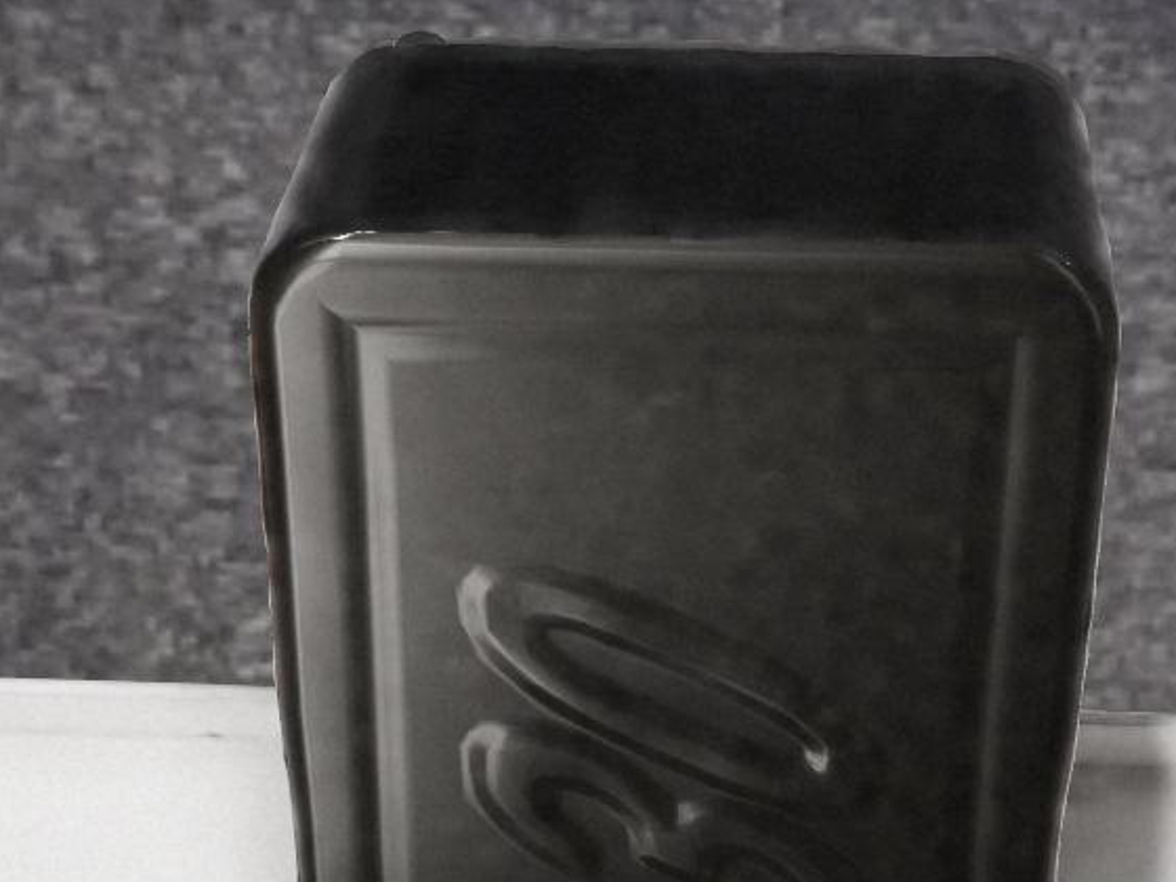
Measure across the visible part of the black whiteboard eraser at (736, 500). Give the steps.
Actual span ≈ 4.9 cm
Edge pixels: (260, 500), (1101, 500)
Span in pixels = 1101 - 260 = 841 px
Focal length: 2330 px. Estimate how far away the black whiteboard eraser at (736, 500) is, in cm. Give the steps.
Depth = focal length · actual span / span in pixels = 2330 · 4.9 / 841 = 13.6 cm
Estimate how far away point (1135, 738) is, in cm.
18.2
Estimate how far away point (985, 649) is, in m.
0.14
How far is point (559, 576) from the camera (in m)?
0.14
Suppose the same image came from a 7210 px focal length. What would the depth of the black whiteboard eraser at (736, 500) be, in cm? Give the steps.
Depth = focal length · actual span / span in pixels = 7210 · 4.9 / 841 = 42.0 cm
